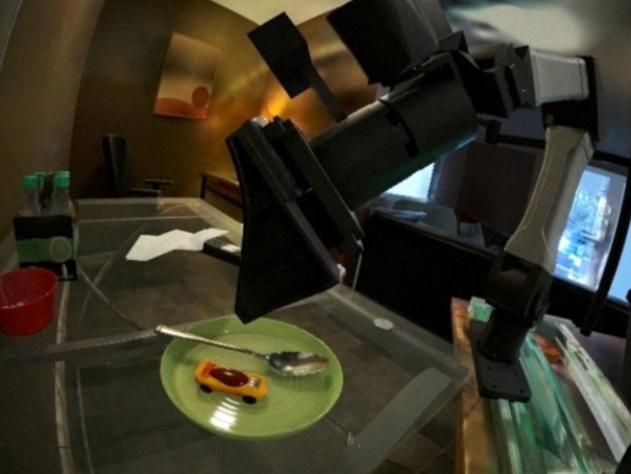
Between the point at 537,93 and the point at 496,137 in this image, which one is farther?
the point at 496,137

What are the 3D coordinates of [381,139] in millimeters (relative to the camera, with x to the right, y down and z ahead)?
(38, -57, 165)

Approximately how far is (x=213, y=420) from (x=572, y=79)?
514mm

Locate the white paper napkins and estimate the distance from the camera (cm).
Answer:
[161,245], 60.3 cm

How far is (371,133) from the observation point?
0.17 meters

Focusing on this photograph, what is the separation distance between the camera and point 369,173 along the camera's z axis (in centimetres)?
17.2

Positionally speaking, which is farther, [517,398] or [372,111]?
[517,398]

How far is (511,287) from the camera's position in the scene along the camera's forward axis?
298 mm

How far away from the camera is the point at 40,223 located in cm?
32.5

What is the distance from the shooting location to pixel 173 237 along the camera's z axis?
0.67 meters

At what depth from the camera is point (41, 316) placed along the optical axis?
24.6cm

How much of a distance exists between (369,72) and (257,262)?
0.13 meters

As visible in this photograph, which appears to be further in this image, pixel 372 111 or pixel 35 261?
pixel 35 261

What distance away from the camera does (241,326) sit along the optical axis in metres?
0.36

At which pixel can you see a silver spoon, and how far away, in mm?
[283, 361], 312 mm

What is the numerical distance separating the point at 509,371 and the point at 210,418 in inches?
14.09

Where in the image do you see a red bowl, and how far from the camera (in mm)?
(8, 285), 260 mm

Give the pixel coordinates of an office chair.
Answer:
(115, 185)

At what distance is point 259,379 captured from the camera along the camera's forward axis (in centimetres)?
25.9

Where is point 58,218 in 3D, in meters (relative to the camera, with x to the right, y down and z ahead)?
(-0.400, -0.032, 0.346)

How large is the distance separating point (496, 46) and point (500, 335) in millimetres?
336
